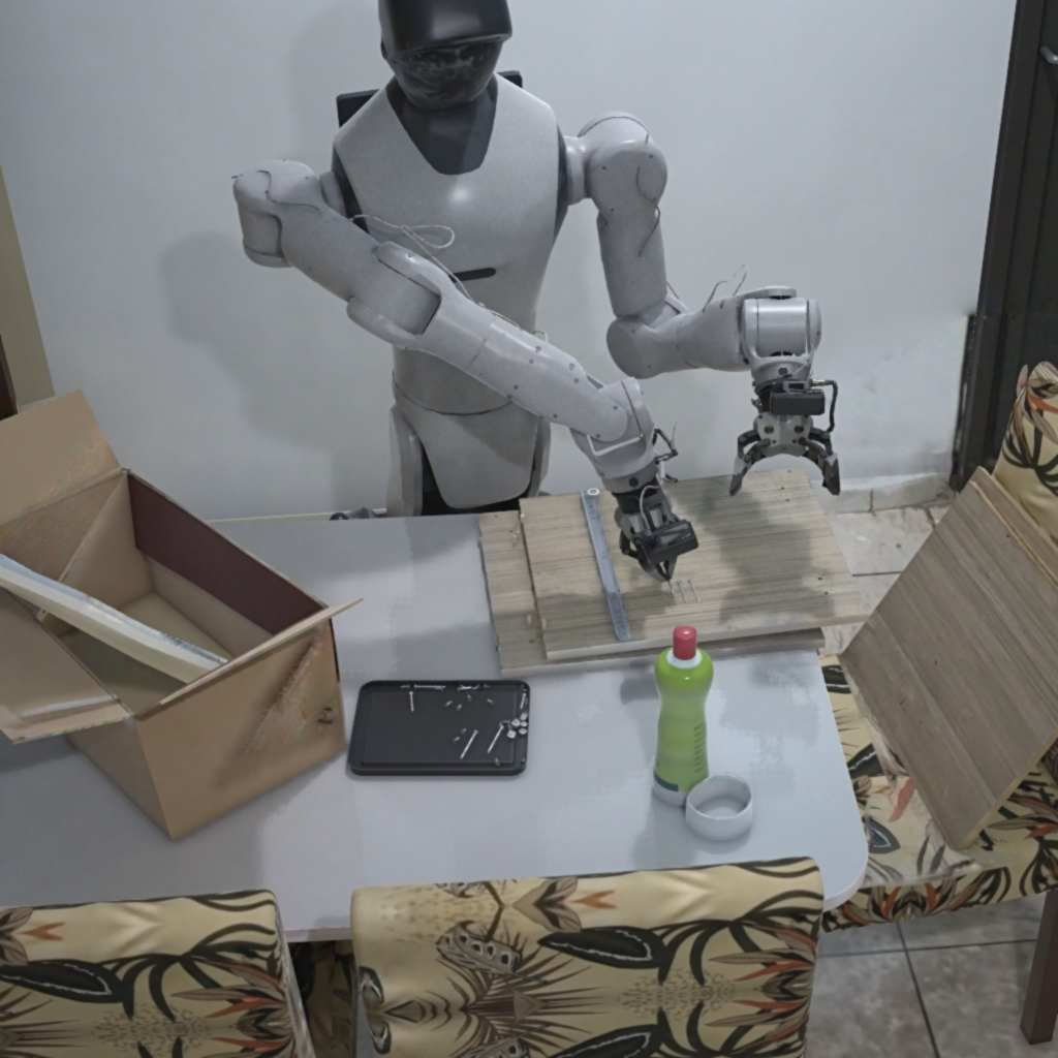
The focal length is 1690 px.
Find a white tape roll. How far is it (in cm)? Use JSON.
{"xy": [714, 829], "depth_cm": 197.5}
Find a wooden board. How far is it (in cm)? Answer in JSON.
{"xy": [983, 693], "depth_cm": 235.0}
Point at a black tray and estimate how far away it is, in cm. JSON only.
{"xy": [428, 734], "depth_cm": 213.9}
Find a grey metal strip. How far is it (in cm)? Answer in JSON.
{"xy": [592, 528], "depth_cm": 244.5}
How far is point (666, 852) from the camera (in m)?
1.971
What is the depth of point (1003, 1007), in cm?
269.2
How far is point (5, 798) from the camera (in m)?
2.082
